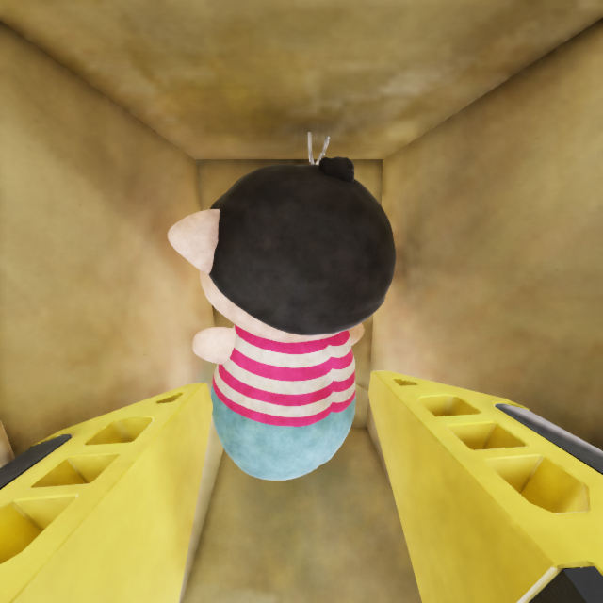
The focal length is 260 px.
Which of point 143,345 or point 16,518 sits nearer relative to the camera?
point 16,518

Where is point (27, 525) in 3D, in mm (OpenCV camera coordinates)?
(-46, 38, 44)

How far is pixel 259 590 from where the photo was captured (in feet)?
0.44

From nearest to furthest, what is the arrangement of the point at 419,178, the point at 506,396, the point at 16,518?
the point at 16,518 < the point at 506,396 < the point at 419,178

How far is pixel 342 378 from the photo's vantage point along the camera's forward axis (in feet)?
0.46

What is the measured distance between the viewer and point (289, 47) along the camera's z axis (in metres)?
0.06

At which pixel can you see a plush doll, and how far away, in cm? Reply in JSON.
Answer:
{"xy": [257, 244], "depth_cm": 9.8}

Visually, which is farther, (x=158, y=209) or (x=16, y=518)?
(x=158, y=209)

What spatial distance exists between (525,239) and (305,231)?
0.07 metres

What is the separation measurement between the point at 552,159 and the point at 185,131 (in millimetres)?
137

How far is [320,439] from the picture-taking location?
136mm

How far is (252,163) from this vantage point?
174 millimetres

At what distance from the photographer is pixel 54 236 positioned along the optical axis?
0.07 metres

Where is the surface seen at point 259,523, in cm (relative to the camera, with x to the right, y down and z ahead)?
(-2.7, 14.1, 16.6)

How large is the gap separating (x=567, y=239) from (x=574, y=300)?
0.049ft

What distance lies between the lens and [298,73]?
75mm

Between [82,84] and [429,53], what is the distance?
0.10 m

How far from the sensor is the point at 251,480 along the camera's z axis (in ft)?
0.63
